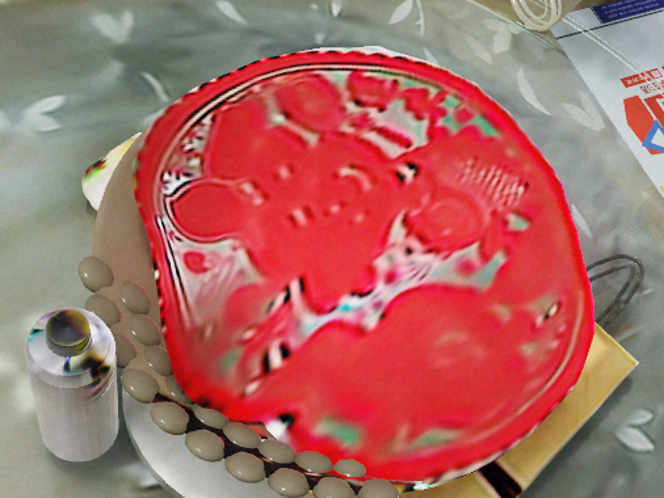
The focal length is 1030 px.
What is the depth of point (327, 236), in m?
0.683
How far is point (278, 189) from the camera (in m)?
0.685
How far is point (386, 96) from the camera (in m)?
0.737
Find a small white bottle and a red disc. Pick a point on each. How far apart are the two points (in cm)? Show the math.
Small white bottle: pixel (79, 421), depth: about 60.7 cm
Red disc: pixel (444, 228), depth: about 71.0 cm
Gap across the image: about 24.8 cm
Depth gap = 71.0 - 60.7 = 10.3 cm
Total distance = sqrt(gap across the image^2 + depth gap^2) = sqrt(24.8^2 + 10.3^2) = 26.9 cm
